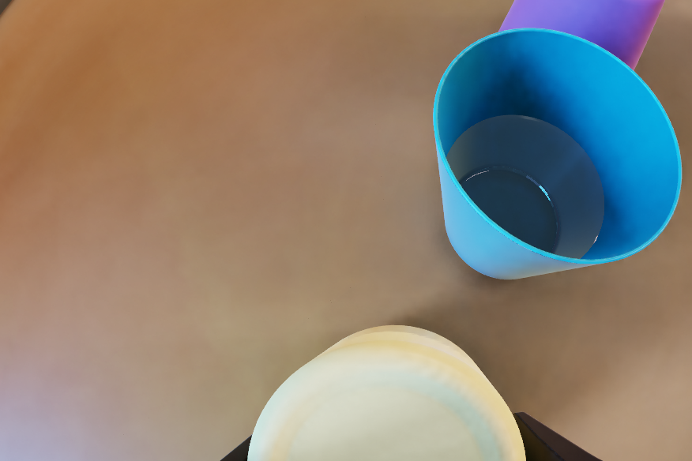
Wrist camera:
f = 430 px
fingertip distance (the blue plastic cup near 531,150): 11.8 centimetres
